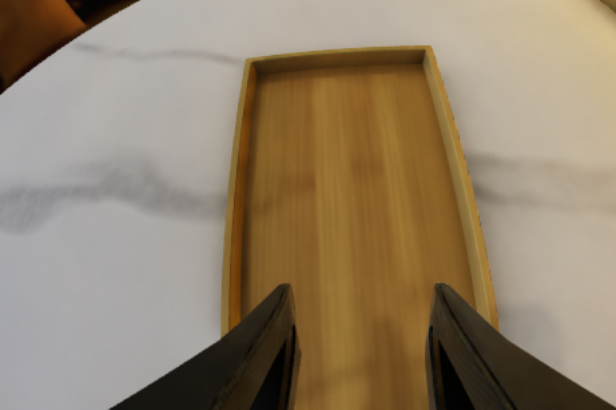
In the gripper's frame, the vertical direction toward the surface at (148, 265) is down.
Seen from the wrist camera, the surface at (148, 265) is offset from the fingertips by 13 cm to the left.
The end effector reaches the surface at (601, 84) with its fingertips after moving 22 cm to the right, 4 cm up and 21 cm forward.
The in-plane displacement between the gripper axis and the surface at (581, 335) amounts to 14 cm to the right and 8 cm down.
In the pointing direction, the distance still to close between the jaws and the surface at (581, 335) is 4 cm.
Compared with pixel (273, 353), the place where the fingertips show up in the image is higher.
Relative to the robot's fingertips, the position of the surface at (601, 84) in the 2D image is higher.
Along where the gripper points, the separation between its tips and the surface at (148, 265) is 8 cm.
